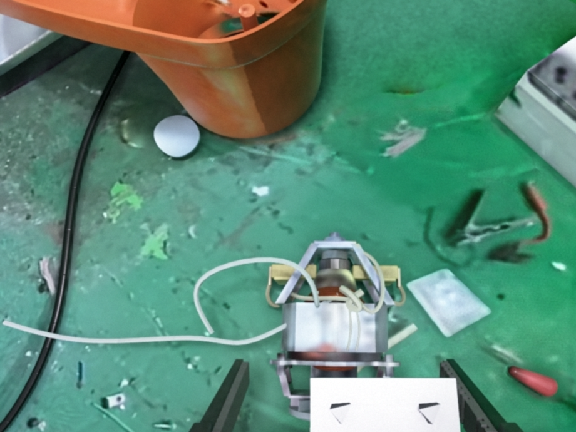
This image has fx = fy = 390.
The image puts the white cord near [267, 335] at a depth of 25.3 centimetres.
Width-wise, the white flat rectangle near [438, 304] comes in at 4.9 centimetres.
The distance between the lens and the red tapered cylinder near [531, 377] is 28.1 centimetres.
